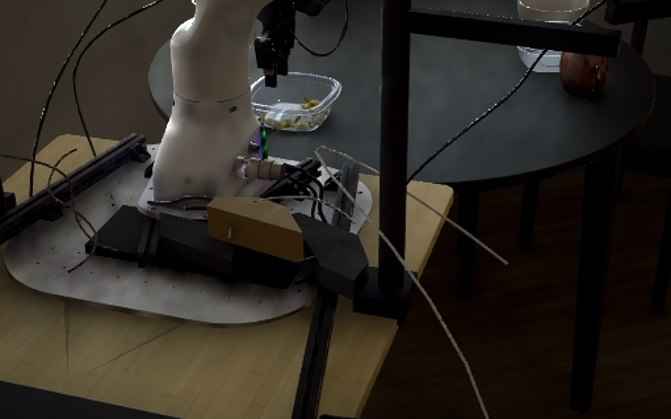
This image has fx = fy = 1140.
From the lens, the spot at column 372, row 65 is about 8.0 feet away.
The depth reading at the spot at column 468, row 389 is 8.7 feet.
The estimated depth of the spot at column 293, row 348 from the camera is 4.6 feet.
